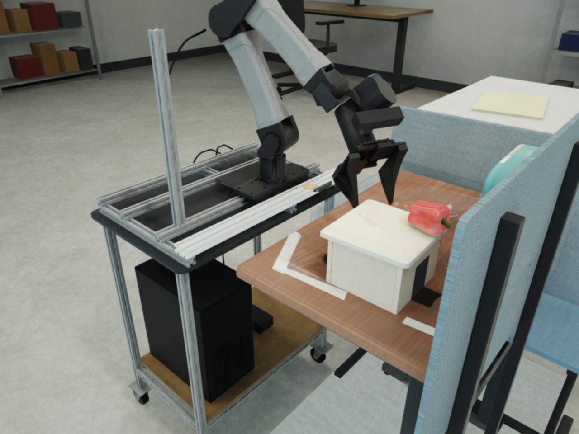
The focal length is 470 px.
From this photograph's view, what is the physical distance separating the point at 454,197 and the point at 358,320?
0.51m

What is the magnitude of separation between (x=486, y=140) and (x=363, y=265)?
1.946 feet

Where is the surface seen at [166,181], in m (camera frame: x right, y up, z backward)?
(-0.305, 0.087, -1.171)

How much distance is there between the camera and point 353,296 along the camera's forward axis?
77.3cm

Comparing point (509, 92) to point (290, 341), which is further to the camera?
point (509, 92)

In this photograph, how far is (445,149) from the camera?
1.20m

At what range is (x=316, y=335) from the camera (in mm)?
1432

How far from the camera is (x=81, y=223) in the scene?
91.79 inches

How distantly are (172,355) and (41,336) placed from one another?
689 millimetres

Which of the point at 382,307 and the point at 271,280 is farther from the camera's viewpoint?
the point at 271,280

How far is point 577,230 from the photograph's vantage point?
3.424 feet

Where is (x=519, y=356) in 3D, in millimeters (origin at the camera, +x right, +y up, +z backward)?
(445, -269, -914)

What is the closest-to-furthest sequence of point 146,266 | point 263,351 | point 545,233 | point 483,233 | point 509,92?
point 483,233 → point 545,233 → point 146,266 → point 263,351 → point 509,92

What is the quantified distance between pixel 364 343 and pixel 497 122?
1.02 metres

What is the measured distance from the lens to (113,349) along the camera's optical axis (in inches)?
62.41

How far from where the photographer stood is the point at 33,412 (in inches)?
53.65

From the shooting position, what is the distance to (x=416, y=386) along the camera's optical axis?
0.66 metres
